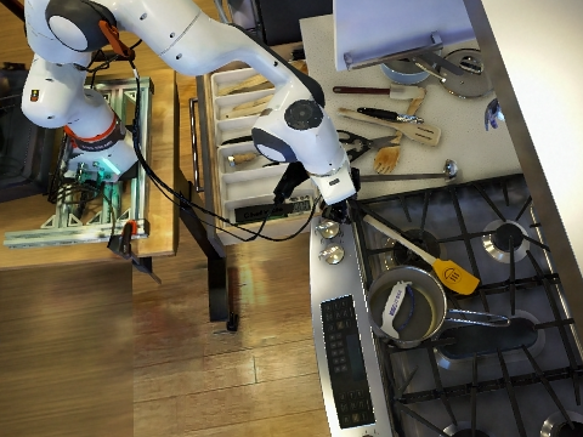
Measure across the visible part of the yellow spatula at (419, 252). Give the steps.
Actual span ≈ 31.9 cm
Endpoints: (365, 214), (473, 290)
Apparent span = √((473 − 365)² + (290 − 214)²) = 132 px
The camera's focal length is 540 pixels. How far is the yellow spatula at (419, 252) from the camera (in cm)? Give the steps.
Depth = focal length × actual span ÷ apparent span = 540 × 31.9 ÷ 132 = 130.5 cm
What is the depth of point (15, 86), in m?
1.447
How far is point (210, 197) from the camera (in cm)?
150.1
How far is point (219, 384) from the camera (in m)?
2.137
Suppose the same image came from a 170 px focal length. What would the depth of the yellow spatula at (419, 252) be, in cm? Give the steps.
Depth = focal length × actual span ÷ apparent span = 170 × 31.9 ÷ 132 = 41.1 cm
